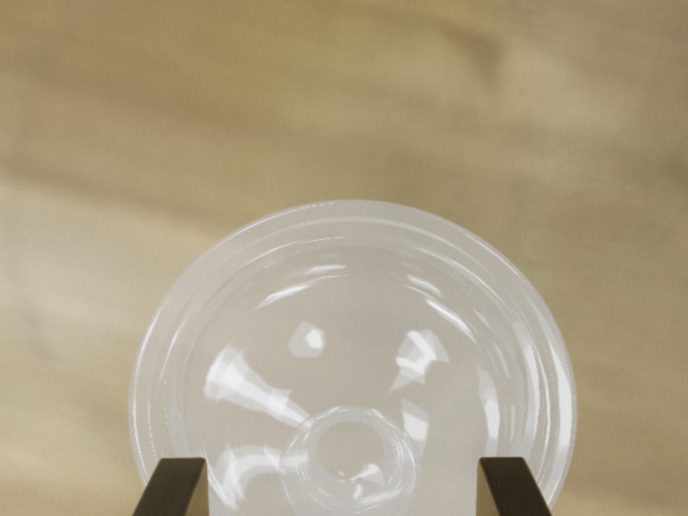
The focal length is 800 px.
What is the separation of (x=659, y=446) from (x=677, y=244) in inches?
1.81

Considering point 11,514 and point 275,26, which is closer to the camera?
point 275,26

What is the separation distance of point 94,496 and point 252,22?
0.11m

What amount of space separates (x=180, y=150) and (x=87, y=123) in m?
0.02

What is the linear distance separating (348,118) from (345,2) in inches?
0.90

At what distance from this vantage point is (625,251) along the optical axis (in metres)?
0.17

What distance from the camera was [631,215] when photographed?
16.8cm

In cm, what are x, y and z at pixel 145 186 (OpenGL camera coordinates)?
(-4.2, 1.5, -16.9)

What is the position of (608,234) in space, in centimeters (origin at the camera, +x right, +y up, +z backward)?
(5.6, 0.5, -16.9)

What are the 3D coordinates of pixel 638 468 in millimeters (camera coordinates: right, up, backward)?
(66, -47, -180)

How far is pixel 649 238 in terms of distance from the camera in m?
0.17

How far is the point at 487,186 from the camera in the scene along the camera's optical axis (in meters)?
0.17

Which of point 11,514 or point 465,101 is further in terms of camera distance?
point 11,514

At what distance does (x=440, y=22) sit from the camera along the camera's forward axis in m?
0.16

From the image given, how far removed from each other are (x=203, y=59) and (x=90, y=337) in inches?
2.56

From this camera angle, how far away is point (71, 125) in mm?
166

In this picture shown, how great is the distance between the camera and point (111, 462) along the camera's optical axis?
18.2 cm

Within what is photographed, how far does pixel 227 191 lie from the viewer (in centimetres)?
16.9

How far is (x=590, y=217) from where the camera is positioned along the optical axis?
0.552 feet

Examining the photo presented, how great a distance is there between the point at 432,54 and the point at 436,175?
0.03 metres
